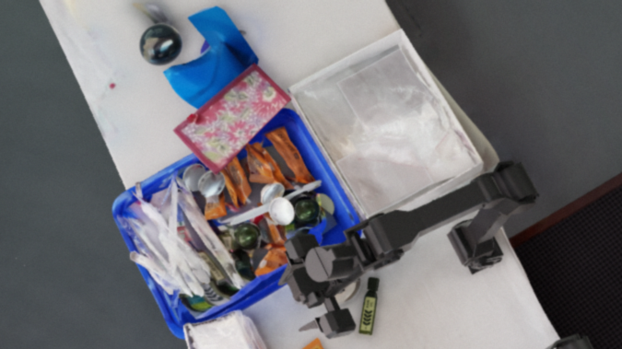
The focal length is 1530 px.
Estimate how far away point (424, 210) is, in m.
2.50
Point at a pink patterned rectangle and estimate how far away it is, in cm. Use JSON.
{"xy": [211, 123], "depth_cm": 297.4}
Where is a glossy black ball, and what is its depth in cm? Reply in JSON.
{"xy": [152, 48], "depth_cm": 303.4}
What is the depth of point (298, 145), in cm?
302.8
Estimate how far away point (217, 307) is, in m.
2.90
